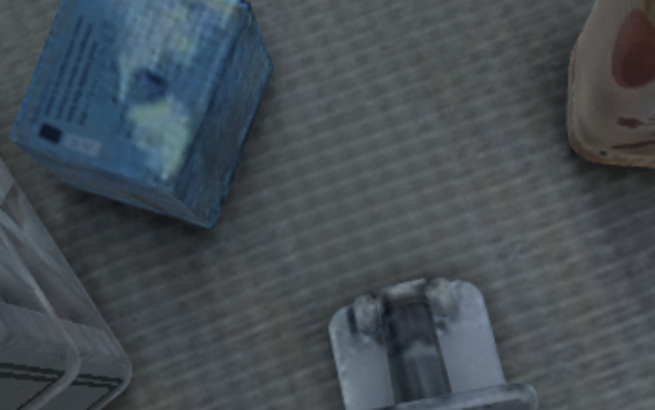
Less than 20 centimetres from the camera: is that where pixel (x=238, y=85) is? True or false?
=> false
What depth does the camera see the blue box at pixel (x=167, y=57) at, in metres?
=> 0.327 metres
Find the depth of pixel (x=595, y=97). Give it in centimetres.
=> 31.4 centimetres
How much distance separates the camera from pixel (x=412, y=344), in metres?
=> 0.313 metres
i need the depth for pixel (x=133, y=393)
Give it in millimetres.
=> 358 millimetres
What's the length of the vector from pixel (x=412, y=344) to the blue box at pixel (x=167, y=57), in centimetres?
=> 14.4 centimetres
